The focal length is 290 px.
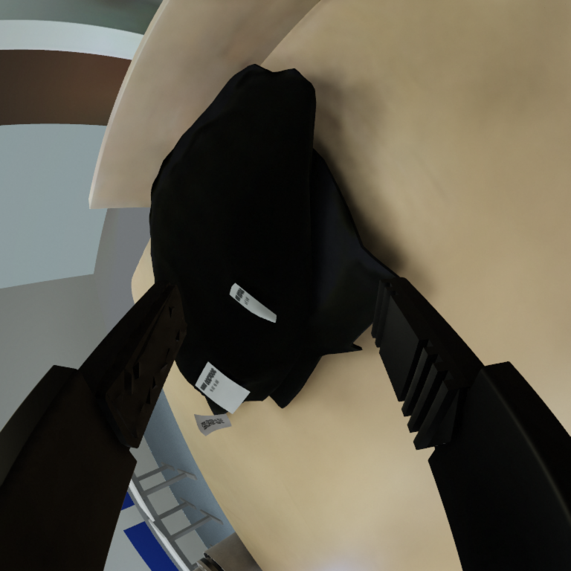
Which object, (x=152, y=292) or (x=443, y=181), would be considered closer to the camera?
(x=152, y=292)

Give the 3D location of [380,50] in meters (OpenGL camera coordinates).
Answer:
(0.072, 0.178, -0.158)

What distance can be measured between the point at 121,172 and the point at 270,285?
41.6cm

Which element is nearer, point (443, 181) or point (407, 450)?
point (443, 181)

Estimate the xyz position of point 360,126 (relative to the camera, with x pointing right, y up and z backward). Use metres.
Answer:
(0.055, 0.118, -0.185)

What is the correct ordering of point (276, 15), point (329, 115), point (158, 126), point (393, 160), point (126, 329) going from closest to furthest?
point (126, 329)
point (393, 160)
point (329, 115)
point (276, 15)
point (158, 126)

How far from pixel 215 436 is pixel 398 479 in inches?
12.30

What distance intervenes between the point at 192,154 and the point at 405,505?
0.357 meters

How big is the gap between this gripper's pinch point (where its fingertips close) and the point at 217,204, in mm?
147

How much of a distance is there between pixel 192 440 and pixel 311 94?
1.937ft

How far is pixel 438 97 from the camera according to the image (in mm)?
142

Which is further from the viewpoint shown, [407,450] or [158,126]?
[158,126]

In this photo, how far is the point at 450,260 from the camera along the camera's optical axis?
0.524 feet

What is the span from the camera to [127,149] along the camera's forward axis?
0.388 meters

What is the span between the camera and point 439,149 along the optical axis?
5.94 inches

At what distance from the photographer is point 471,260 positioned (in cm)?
15.0

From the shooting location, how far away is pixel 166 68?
0.285m

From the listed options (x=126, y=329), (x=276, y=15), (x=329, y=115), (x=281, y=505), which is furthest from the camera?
(x=281, y=505)

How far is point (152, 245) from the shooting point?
23.6 cm

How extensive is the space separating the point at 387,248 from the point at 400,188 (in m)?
0.043

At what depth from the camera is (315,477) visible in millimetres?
271

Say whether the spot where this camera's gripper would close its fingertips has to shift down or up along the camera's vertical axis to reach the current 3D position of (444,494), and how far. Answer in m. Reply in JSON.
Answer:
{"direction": "down", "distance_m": 0.029}

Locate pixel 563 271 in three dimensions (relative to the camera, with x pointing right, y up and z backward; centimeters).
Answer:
(15.9, 0.8, -10.9)

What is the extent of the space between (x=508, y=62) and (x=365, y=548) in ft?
1.567

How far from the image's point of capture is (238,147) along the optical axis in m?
0.186

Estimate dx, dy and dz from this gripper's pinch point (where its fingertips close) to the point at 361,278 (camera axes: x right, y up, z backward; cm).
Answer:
(5.0, 1.0, -10.8)

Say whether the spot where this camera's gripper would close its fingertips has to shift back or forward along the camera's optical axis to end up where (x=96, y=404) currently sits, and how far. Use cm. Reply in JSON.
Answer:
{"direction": "back", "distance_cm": 3.6}
